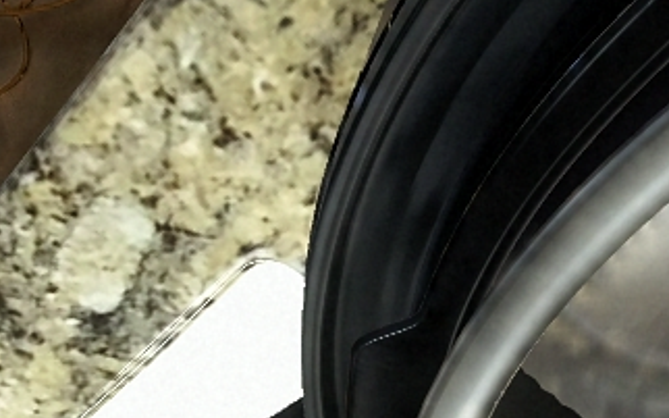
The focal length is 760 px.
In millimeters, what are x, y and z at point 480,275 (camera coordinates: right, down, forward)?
(19, 9, 98)

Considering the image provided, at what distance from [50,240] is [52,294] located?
2.9 centimetres

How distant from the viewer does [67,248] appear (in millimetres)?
356

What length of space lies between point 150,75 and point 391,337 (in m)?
0.229

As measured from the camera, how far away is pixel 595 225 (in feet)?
0.232

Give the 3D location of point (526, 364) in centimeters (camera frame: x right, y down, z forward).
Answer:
(5.8, 4.7, 22.1)

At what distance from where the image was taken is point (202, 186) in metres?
0.331

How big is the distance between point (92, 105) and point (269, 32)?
7.6 centimetres

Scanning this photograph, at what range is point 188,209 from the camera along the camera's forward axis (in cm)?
33.7

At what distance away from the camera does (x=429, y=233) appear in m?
0.113

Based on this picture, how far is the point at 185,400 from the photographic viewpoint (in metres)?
0.597

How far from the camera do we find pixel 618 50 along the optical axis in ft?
0.268

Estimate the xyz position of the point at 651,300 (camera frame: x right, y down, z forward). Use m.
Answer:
(0.099, 0.028, 0.224)

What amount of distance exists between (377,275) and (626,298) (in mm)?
137

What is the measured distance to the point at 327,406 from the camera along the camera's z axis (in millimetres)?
128

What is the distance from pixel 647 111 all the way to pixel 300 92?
225mm

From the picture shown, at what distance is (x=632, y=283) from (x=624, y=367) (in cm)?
3.2

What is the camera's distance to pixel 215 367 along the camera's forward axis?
57.6 cm
